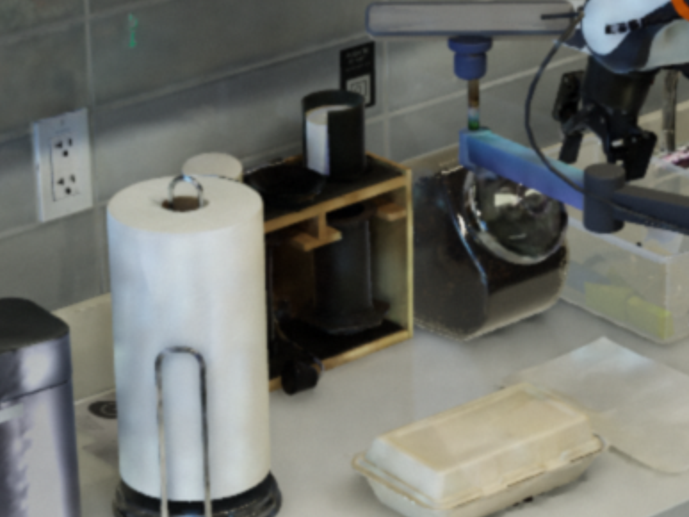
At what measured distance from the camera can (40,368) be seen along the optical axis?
3.044 meters

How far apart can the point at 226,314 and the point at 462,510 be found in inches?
11.80

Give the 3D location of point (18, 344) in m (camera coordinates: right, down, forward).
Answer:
(-0.306, 0.081, 3.032)

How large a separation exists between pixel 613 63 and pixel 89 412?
65.6 cm

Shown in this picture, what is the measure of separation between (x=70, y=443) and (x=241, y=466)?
0.545ft

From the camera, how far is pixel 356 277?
11.428 ft

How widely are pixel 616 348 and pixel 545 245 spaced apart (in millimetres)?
136

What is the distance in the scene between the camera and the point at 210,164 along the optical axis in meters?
3.382

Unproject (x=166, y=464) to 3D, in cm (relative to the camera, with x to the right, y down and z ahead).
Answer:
(-17.1, 19.7, 310.1)

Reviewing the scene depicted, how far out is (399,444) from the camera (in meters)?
3.147

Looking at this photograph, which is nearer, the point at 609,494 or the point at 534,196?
the point at 609,494

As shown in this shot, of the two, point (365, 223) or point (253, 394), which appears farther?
point (365, 223)

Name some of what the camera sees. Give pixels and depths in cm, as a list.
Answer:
- white rectangular sheet (652, 393): 340.5 cm
- paper towel roll (219, 280): 303.1 cm
- takeout container (513, 421): 319.5 cm

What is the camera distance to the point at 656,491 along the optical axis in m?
3.207

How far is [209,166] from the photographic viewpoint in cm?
337.9

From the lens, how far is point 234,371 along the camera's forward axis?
3075mm

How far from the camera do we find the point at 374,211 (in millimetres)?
3473
